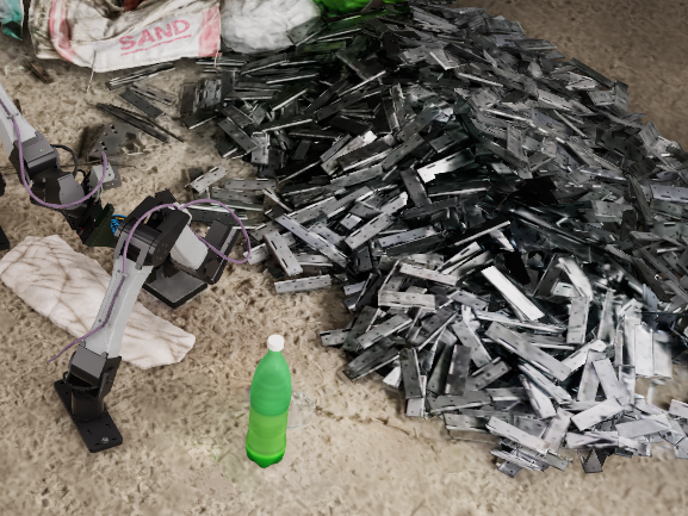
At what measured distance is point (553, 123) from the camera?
13.245 ft

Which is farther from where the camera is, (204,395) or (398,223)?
(398,223)

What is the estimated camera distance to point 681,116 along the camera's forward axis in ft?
13.862

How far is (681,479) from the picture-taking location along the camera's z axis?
3.277m

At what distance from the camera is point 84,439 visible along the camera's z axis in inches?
125.31

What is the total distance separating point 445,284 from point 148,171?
785mm

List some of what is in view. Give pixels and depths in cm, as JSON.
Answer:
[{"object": "green bottle", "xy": [271, 398], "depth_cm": 305.4}, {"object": "white cloth", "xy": [42, 268], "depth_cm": 352.6}, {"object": "hinge", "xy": [370, 356], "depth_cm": 341.6}, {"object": "white stuffed bag", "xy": [252, 7], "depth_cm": 413.5}]

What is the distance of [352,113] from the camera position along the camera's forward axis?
3.921 metres

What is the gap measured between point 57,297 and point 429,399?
2.653 ft

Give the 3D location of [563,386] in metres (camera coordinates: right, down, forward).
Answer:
(0.452, 0.265, 3.416)

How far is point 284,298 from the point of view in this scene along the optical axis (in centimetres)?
356.1

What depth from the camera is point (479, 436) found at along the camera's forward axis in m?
3.310

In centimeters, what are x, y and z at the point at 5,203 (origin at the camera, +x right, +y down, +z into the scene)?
(-75.9, -12.3, 370.8)

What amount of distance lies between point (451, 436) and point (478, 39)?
4.433 ft

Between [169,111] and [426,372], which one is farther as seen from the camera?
[169,111]

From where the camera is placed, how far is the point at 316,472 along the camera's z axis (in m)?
3.196

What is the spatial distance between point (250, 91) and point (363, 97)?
0.298m

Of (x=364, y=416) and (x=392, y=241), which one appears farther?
(x=392, y=241)
